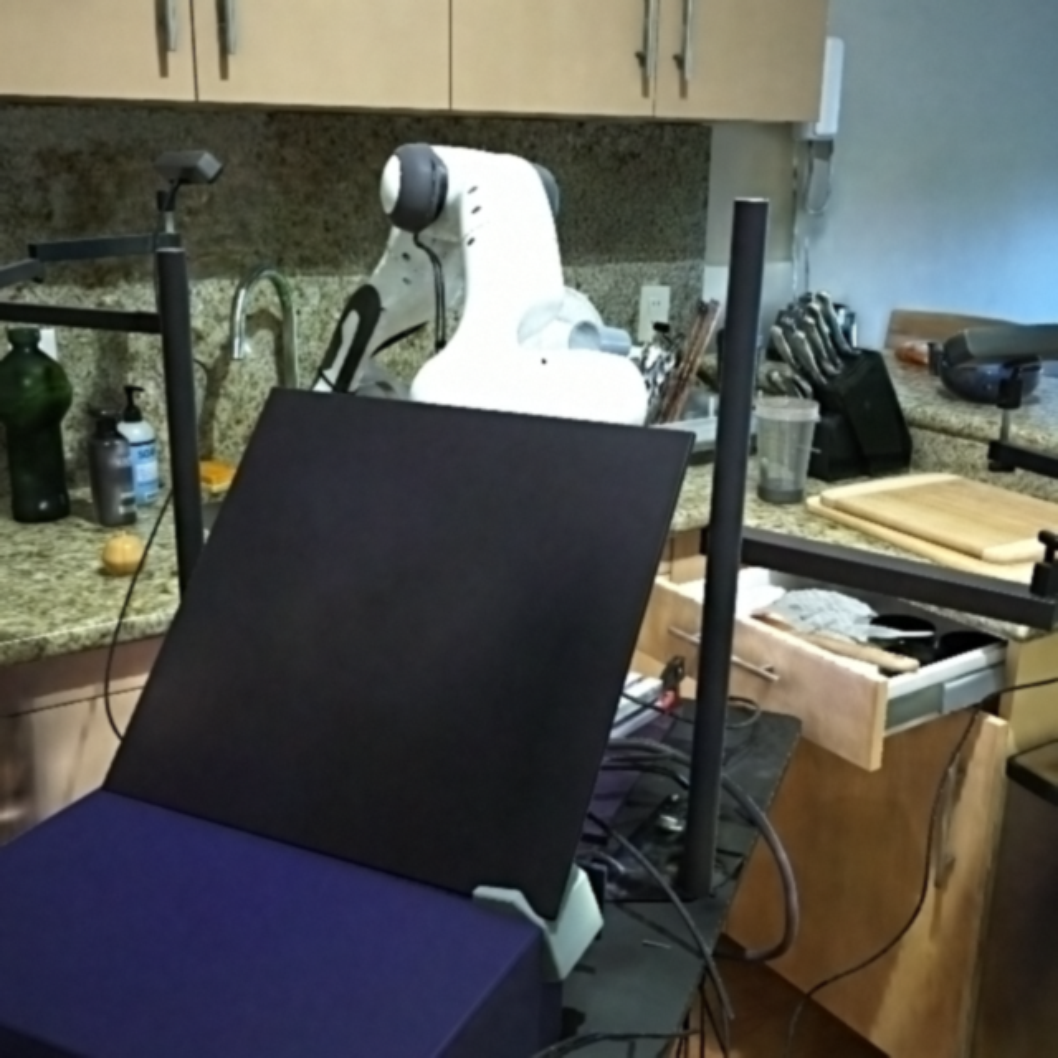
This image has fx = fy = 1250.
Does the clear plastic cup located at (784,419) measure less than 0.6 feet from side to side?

Yes.

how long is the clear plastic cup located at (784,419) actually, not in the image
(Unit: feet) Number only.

0.6

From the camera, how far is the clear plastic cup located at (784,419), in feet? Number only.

6.4

